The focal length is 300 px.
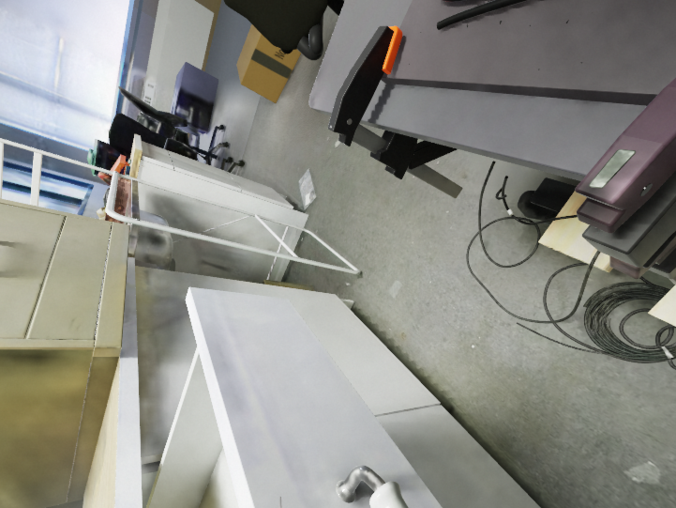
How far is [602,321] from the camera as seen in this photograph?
728 millimetres

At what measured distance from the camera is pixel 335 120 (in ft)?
1.059

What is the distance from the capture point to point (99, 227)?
26.55 inches

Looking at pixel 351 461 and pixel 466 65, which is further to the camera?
pixel 466 65

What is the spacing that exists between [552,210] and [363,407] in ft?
2.588

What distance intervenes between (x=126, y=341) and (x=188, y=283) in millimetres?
350

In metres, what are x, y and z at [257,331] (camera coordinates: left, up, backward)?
(0.084, -0.081, -0.289)

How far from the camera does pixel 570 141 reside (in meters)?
0.201

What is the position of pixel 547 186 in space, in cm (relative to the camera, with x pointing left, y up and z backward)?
(-50.7, 15.4, -81.2)

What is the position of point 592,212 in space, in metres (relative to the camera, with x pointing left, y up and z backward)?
(-0.120, 0.017, -0.158)

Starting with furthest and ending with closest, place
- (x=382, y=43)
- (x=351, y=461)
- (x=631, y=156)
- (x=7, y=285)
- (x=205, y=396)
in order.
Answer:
(x=7, y=285) > (x=205, y=396) > (x=382, y=43) > (x=351, y=461) > (x=631, y=156)

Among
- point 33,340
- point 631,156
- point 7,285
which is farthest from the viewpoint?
point 7,285

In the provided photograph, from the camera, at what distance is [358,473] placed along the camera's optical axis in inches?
6.37

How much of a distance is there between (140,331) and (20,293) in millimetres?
202

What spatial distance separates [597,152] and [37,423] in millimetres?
871

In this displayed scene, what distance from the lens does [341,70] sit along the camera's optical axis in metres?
0.417

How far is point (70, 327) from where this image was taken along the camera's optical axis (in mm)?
458

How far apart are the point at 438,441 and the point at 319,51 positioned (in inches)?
52.05

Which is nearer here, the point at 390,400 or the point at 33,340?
the point at 33,340

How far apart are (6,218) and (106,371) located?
0.379 metres

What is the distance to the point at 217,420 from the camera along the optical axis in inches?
7.59

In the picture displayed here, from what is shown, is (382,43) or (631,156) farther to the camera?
(382,43)

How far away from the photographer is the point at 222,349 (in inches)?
9.53
